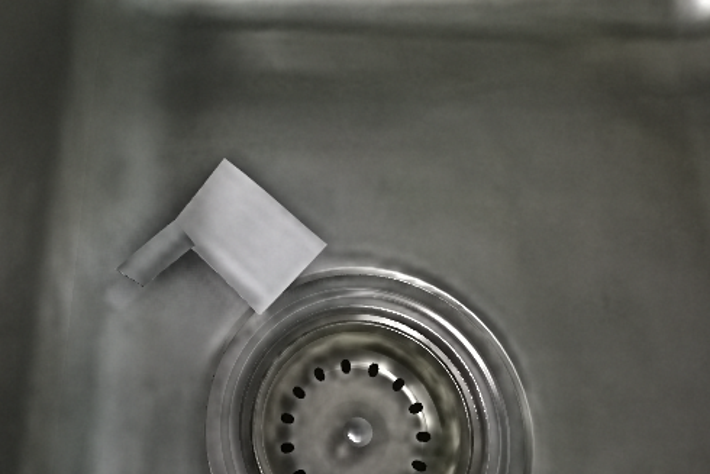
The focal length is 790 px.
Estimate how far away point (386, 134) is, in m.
0.318
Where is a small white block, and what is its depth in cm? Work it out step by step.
Position in the image: (281, 252)
Edges: (178, 215), (271, 304)
Size in pixels = √((271 − 178)² + (304 − 215)²) = 129 px
Real size ≈ 4.6 cm
Depth = focal length × real size / size in pixels = 790 × 4.6 / 129 = 28.2 cm
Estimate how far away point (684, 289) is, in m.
0.294
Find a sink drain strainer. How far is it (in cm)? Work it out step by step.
Position in the image: (328, 425)
Edges: (251, 434), (473, 434)
Size in pixels = 473 − 251 = 222 px
Real size ≈ 8.0 cm
Depth = focal length × real size / size in pixels = 790 × 8.0 / 222 = 28.5 cm
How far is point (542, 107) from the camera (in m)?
0.322
